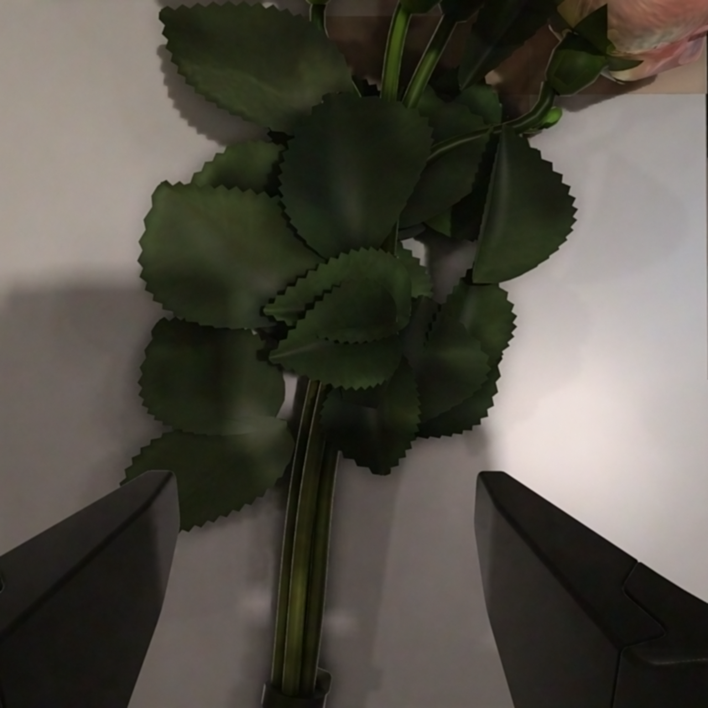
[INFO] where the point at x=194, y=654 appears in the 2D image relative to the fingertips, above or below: below
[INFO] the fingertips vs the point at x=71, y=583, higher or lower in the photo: higher
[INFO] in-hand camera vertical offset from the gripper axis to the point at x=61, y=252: 0.011 metres up
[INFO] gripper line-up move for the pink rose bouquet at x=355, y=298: 0.005 metres to the right; 0.013 metres up
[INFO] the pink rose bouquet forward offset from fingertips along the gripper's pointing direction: 0.071 metres
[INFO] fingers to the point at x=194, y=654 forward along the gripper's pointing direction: 0.080 metres
